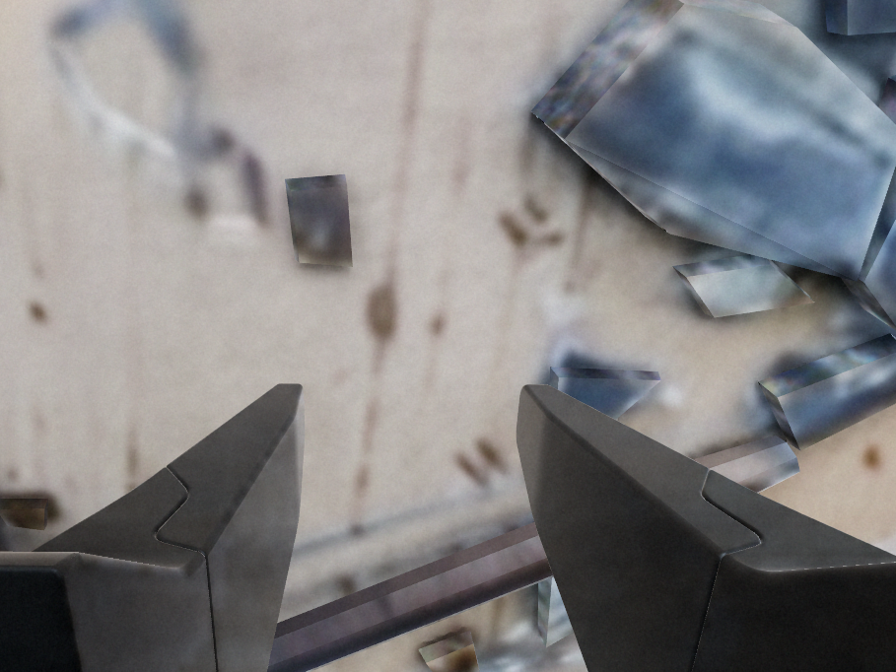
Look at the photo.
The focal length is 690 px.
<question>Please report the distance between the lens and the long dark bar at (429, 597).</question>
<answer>19.1 cm</answer>
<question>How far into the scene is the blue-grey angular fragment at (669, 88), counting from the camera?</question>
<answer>15.3 cm</answer>
